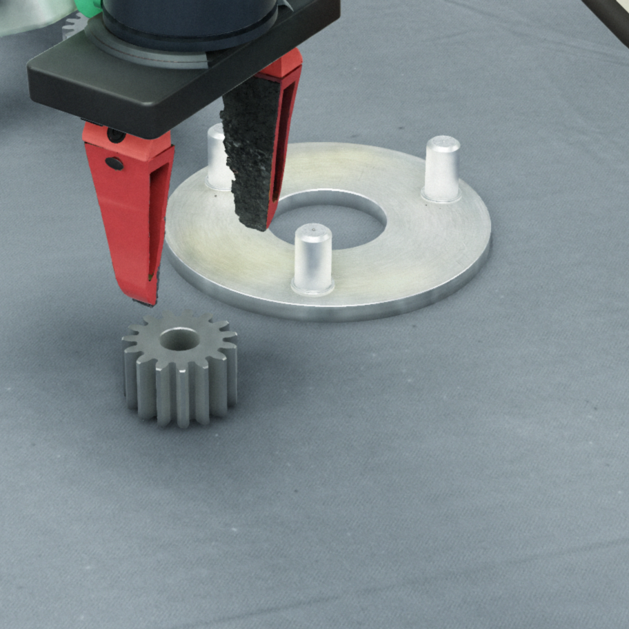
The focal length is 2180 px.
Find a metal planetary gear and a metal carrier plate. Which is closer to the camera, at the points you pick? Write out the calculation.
Metal planetary gear: at (177, 368), depth ≈ 78.2 cm
Metal carrier plate: at (223, 252), depth ≈ 88.7 cm
Comparison: 78.2 < 88.7
Answer: metal planetary gear
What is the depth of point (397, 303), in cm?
86.0
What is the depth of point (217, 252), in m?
0.89
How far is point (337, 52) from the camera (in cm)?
106.5
